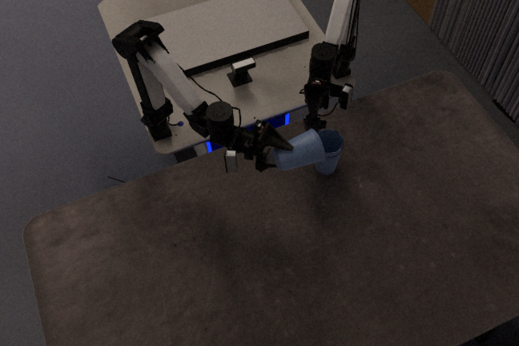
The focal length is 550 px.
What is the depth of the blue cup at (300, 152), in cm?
131.6
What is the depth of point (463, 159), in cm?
159.5
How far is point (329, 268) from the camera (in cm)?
141.1
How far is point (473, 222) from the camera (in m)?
1.482
